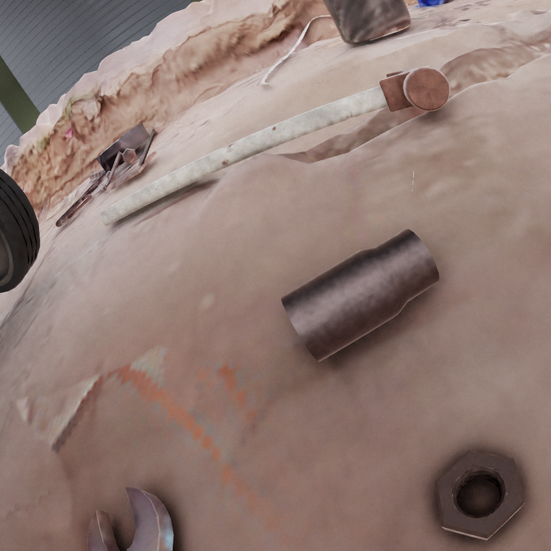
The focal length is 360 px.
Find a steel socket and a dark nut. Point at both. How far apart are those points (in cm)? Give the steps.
Steel socket: at (336, 322), depth: about 8.4 cm
Dark nut: at (457, 473), depth: about 5.2 cm
Gap in the image plane: about 3.0 cm
Depth gap = 8.4 - 5.2 = 3.2 cm
Straight-line distance = sqrt(gap in the image plane^2 + depth gap^2) = sqrt(3.0^2 + 3.2^2) = 4.4 cm
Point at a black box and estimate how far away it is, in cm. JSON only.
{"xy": [130, 148], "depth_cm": 55.6}
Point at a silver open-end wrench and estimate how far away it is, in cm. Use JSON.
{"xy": [148, 509], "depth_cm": 7.8}
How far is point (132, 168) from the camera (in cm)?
45.8
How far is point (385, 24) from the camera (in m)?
0.391
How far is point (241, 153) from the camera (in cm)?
25.4
